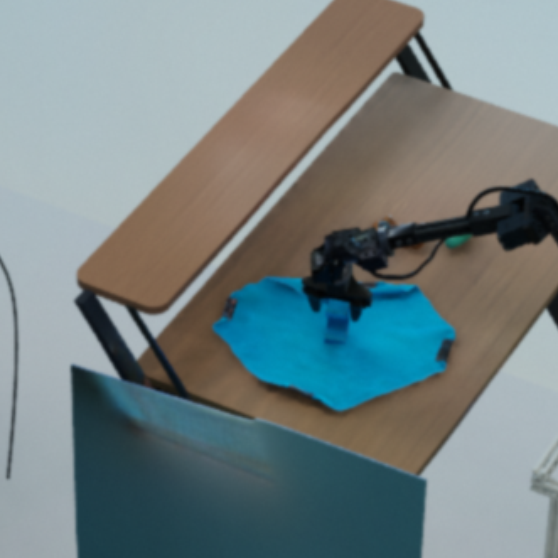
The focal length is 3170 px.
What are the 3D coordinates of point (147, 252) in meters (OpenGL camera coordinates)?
(-0.185, 0.038, -4.461)

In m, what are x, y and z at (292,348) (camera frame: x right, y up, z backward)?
(0.019, -0.098, -4.505)

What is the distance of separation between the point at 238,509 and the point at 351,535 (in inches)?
7.10

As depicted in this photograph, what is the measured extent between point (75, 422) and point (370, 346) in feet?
1.415

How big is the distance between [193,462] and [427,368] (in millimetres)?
360

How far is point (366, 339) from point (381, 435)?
0.199m

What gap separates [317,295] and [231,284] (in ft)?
0.671

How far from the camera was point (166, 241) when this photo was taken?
4479 millimetres

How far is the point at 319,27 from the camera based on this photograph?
4881mm

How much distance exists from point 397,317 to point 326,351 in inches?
5.01

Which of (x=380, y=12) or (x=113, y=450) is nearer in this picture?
(x=113, y=450)

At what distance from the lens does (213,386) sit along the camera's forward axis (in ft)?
14.576

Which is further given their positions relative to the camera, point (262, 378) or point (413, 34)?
point (413, 34)

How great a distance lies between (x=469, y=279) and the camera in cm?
463.3

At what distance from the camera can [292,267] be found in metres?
4.646

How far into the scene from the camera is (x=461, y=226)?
168.98 inches

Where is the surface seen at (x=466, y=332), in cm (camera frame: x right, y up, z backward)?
(26.8, -7.7, -454.1)

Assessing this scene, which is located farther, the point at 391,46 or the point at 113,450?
the point at 391,46

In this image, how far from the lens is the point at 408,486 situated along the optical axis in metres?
4.218

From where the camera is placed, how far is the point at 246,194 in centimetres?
456.4

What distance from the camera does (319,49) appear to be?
4.838 metres
